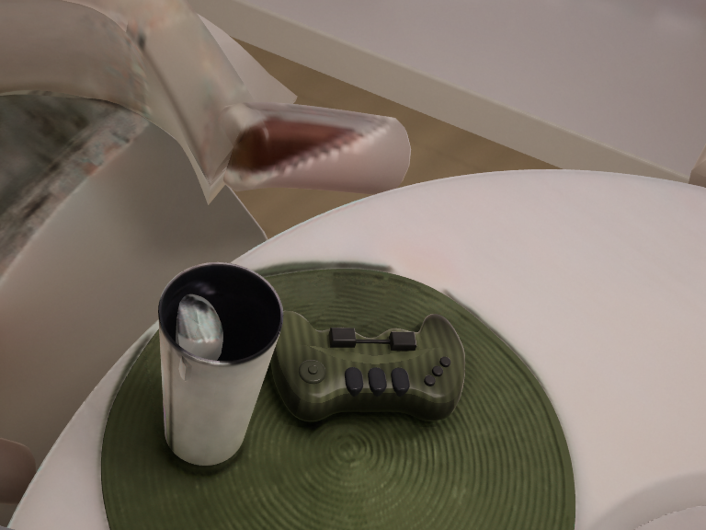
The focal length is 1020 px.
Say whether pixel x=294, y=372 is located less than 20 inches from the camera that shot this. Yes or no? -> no
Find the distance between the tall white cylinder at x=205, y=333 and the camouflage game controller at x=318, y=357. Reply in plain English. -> Measured point to point, the tall white cylinder at x=205, y=333 and the camouflage game controller at x=318, y=357 are 6.4 inches apart.
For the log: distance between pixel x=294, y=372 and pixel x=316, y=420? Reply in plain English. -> Measured in 3D, the distance from pixel x=294, y=372 to pixel x=316, y=420 is 1.7 inches.
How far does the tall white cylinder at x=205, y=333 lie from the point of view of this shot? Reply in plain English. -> The scene depth at the tall white cylinder at x=205, y=333 is 26.5 inches.
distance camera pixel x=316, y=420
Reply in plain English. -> Looking through the camera, pixel x=316, y=420 is about 32.0 inches away.
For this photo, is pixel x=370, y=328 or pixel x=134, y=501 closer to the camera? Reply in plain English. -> In this photo, of pixel x=370, y=328 and pixel x=134, y=501, the one closer to the camera is pixel x=134, y=501.
